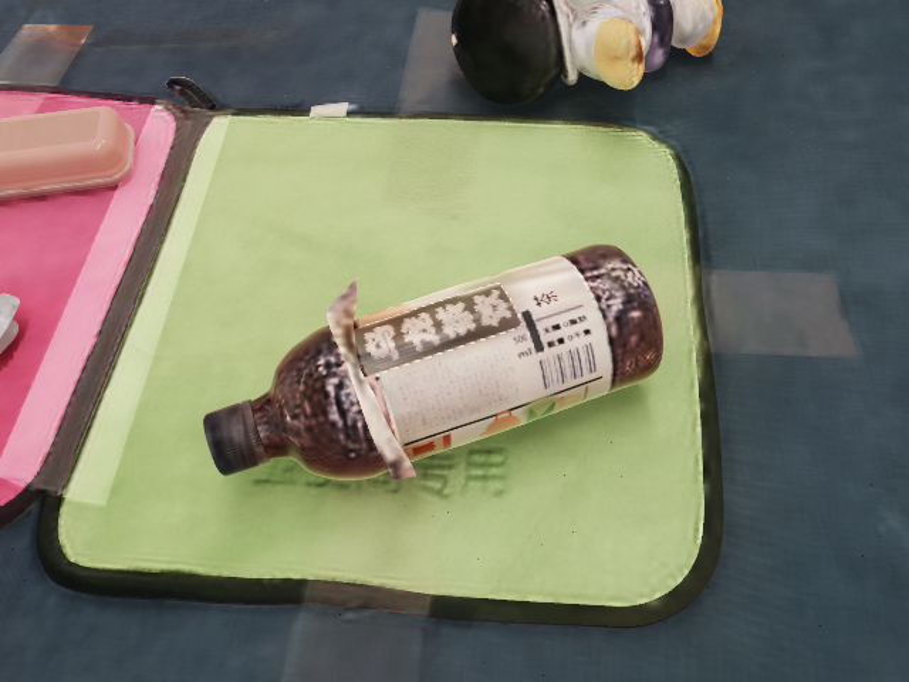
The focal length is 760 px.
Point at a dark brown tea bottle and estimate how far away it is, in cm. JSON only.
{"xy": [575, 345], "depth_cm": 30.6}
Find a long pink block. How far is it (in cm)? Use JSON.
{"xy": [22, 155], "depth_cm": 42.1}
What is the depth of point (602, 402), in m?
0.355
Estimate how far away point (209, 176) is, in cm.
44.5
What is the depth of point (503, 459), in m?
0.339
